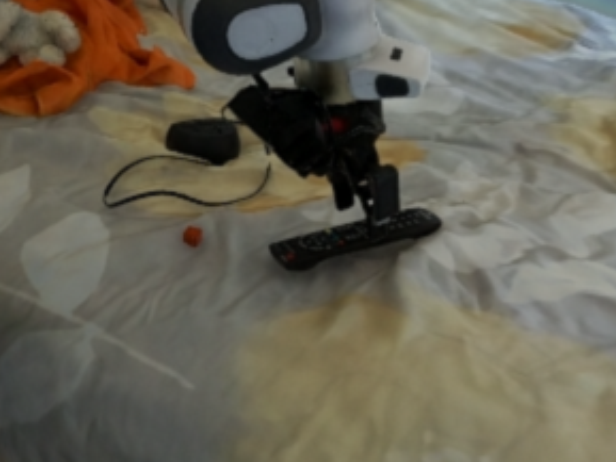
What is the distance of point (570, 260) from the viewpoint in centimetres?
93.8

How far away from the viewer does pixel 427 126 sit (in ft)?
4.043

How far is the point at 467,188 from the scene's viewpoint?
1.080m

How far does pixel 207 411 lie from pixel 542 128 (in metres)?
0.740

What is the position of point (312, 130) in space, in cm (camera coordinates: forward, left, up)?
(75.1, -0.4, 9.1)

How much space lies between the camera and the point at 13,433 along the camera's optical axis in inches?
34.75

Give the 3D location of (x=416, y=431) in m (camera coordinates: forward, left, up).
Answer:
(0.698, -0.094, -0.173)

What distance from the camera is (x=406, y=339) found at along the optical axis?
78.3cm

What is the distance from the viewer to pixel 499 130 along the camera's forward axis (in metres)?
1.233

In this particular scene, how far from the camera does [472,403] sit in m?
0.714

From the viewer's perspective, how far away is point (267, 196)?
105.3cm

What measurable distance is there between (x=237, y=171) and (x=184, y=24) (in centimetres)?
38.0

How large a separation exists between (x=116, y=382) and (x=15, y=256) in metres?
0.197
